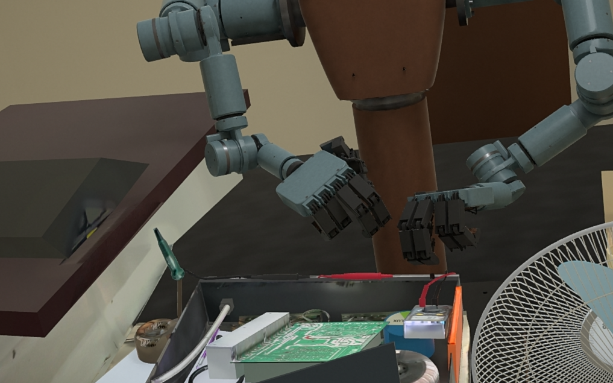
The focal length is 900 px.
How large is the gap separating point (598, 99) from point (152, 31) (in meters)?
0.78

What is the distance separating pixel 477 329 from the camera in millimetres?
1122

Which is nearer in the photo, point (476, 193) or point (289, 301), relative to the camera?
point (476, 193)

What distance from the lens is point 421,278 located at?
1.53 metres

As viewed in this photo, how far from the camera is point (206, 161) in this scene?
1619 mm

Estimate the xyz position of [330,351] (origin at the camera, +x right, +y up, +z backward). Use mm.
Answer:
(33, -222, -1251)

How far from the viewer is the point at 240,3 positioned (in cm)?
182.7

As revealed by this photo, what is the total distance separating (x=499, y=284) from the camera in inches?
89.60

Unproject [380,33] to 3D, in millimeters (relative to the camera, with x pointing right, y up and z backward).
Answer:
(144, 306, -1746)

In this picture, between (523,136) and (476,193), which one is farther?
(523,136)

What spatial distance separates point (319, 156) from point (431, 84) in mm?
414

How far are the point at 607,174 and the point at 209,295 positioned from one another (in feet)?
3.04

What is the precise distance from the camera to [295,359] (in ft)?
3.97

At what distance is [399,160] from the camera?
186.0cm

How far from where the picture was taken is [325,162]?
1469 millimetres

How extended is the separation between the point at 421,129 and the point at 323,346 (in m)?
0.70

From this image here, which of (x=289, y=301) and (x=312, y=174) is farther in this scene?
(x=289, y=301)

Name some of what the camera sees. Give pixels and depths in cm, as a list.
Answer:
- white tube (164,376): 133.3 cm
- grey multimeter (419,318): 136.4 cm
- orange rectangular panel (457,330): 135.9 cm
- red test probe (376,275): 153.8 cm
- green soldering iron (167,257): 154.9 cm
